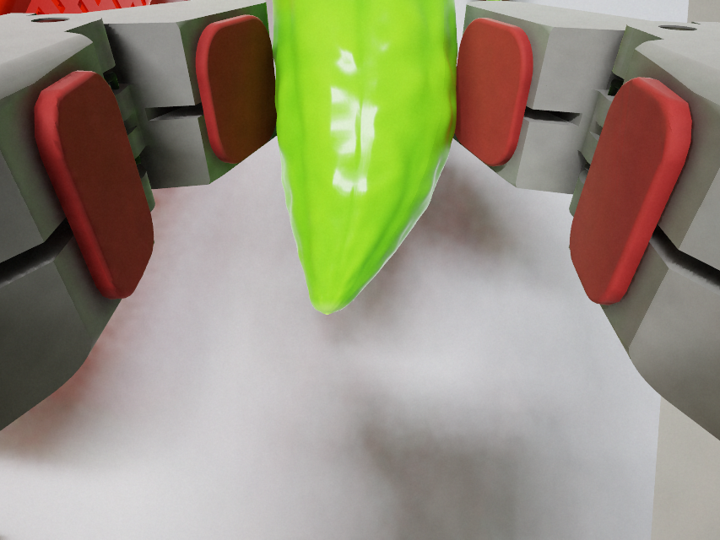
Prompt: Depth difference? pixel (581, 20) vs. pixel (10, 242). A rough figure will do.
Response: 4 centimeters

Prompt: Give me the depth of pixel (386, 355). A rough figure will do.
Response: 20 centimeters

Prompt: Please report the distance between the lens and pixel (248, 254). A rough figure will do.
Response: 21 centimeters

Prompt: distance from camera to pixel (609, 375)? A rough figure will do.
Response: 21 centimeters

Prompt: Given pixel (429, 129) and pixel (560, 246), return the one closer to the camera.
Response: pixel (429, 129)

